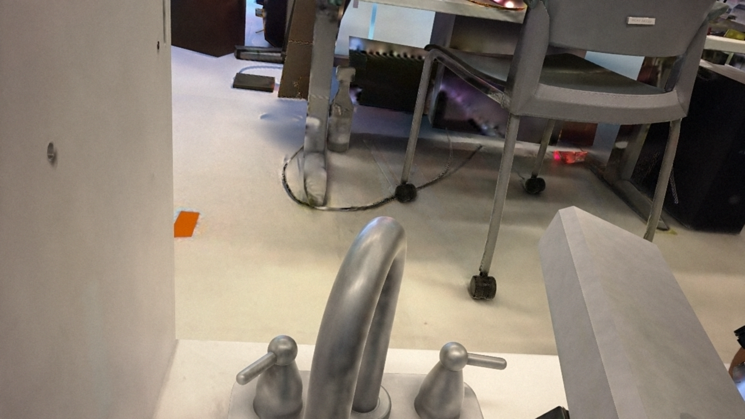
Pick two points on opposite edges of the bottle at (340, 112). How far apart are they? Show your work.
True size: about 28.4 cm
Endpoints: (336, 152), (346, 66)
Apparent size = sqrt((346 - 336)^2 + (152 - 66)^2) = 87 px
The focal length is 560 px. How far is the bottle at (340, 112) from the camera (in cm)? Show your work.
Depth = focal length * true size / apparent size = 560 * 28.4 / 87 = 182.8 cm
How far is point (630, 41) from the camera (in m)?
1.13
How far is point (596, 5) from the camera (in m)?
1.07
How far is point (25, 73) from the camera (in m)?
0.14
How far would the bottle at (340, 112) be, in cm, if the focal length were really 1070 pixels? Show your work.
Depth = focal length * true size / apparent size = 1070 * 28.4 / 87 = 349.3 cm
